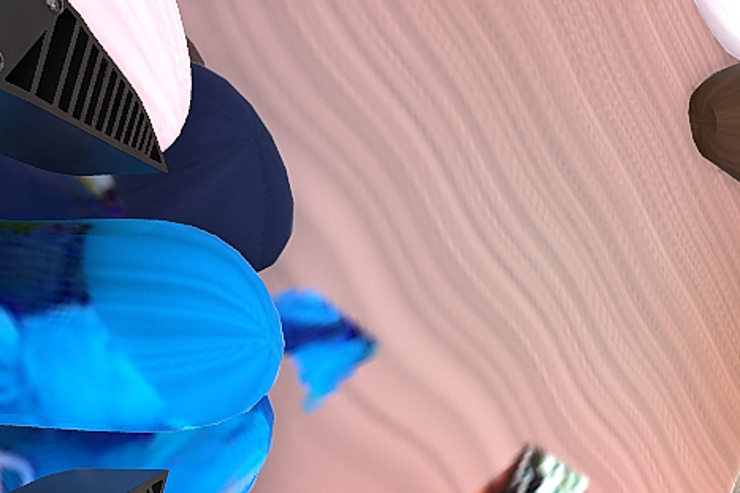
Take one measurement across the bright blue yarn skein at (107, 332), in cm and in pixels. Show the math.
Physical size ≈ 5.8 cm
Opposite edges: (106, 430), (110, 218)
Apparent size = √((110 − 106)² + (430 − 218)²) = 212 px
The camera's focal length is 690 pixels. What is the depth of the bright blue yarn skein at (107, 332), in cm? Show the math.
Depth = focal length × physical size / apparent size = 690 × 5.8 / 212 = 18.9 cm
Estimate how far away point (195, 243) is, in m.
0.190
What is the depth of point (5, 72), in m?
0.112
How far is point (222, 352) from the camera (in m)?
0.182
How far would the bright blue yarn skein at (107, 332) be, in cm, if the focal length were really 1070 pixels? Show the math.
Depth = focal length × physical size / apparent size = 1070 × 5.8 / 212 = 29.3 cm
